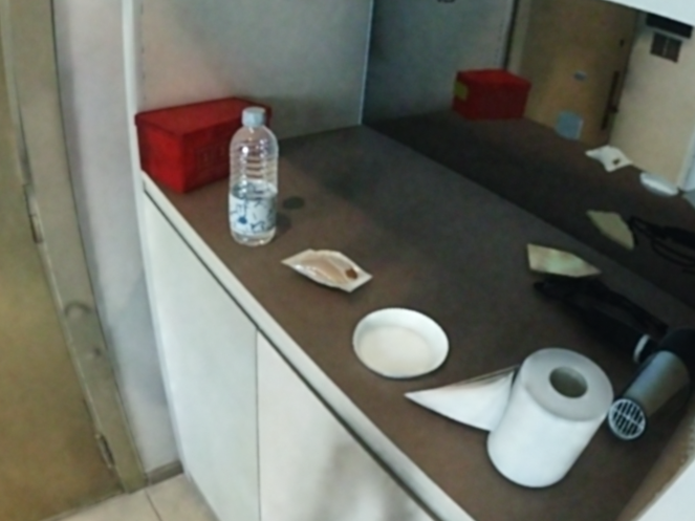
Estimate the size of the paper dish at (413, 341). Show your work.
Physical span ≈ 10.5 cm
Edge pixels: (353, 343), (446, 343)
Span in the image = 446 - 353 = 93 px
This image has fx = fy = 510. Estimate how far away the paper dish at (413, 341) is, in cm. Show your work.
Depth = focal length × physical span / span in the image = 510 × 10.5 / 93 = 57.6 cm
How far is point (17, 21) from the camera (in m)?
0.704
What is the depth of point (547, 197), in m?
0.828
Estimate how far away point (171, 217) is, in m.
0.846
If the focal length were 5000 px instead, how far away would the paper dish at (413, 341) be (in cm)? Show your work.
Depth = focal length × physical span / span in the image = 5000 × 10.5 / 93 = 564.5 cm
